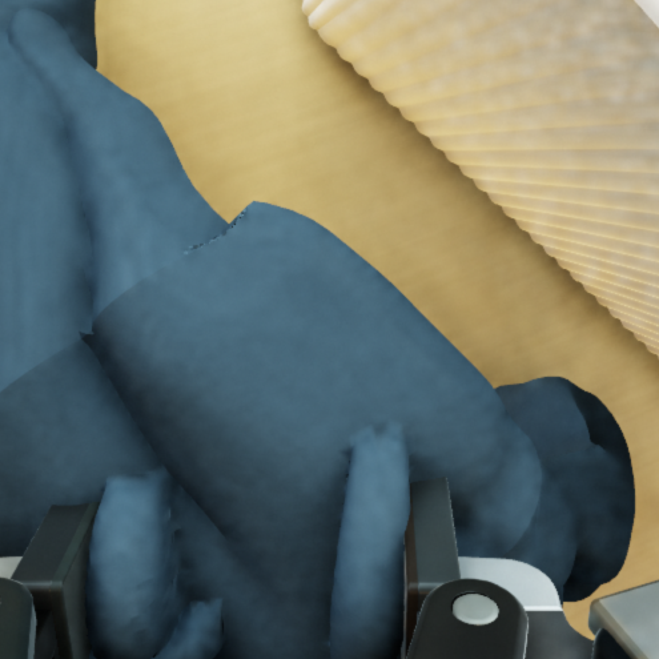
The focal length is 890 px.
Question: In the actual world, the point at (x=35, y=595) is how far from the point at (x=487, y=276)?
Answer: About 18.8 cm, straight-line.

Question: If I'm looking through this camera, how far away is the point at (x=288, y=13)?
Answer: Roughly 24.4 cm from the viewpoint.

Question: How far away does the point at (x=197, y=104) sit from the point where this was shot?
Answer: 24.3 cm.

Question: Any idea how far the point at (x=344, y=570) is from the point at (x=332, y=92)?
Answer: Straight line: 16.7 cm.

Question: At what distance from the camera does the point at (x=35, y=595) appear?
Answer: About 11.0 cm from the camera.

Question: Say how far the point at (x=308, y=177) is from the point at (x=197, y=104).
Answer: It comes to 3.6 cm.

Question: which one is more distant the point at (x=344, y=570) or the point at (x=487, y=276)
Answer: The point at (x=487, y=276), it's more distant.

